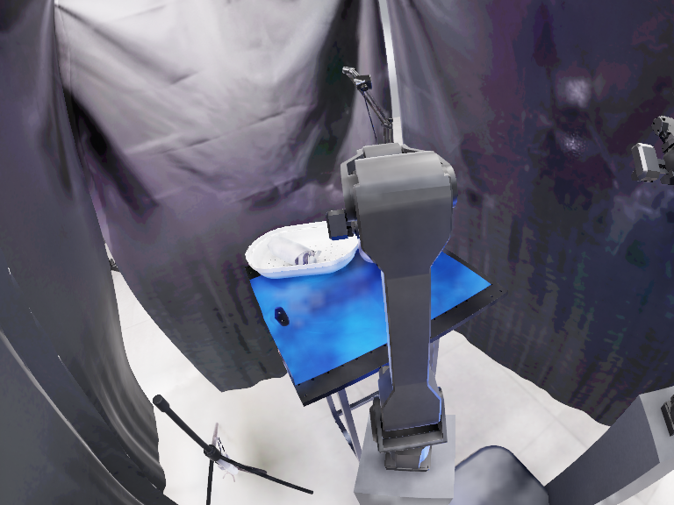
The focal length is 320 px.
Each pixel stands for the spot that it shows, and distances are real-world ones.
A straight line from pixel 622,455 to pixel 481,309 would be 448 millimeters long.
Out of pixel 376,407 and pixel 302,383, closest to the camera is pixel 376,407.
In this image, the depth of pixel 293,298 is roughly 746 millimeters.
